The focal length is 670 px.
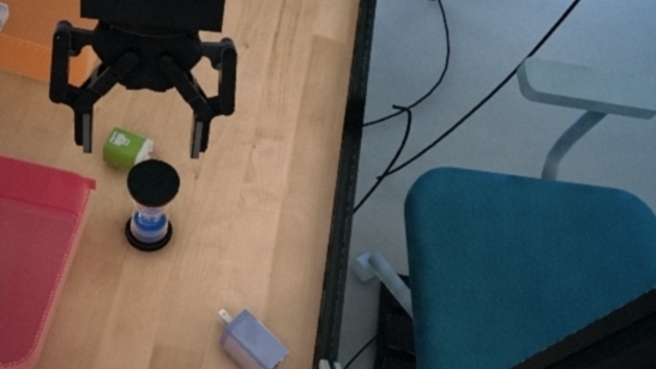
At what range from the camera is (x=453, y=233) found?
42.12 inches

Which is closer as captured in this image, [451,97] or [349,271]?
[349,271]

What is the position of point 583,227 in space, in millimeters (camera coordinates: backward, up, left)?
(-1144, -73, -435)

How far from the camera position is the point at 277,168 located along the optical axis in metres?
0.753

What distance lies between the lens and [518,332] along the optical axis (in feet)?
3.312

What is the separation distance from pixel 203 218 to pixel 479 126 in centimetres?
134.5

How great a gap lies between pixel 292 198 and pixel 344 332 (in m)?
0.818

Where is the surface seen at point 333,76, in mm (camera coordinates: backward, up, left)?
(-846, 137, -7)

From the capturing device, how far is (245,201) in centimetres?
72.0

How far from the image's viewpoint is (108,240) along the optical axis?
0.657 metres

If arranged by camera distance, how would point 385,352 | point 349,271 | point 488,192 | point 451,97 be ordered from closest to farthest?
point 488,192, point 385,352, point 349,271, point 451,97

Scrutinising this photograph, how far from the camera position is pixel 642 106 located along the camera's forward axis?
1.052 meters

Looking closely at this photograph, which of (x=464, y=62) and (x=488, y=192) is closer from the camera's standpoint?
(x=488, y=192)

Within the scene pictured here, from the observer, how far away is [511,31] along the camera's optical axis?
214.4cm

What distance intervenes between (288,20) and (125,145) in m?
0.302

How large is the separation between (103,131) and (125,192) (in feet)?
0.258

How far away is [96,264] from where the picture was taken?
642 mm
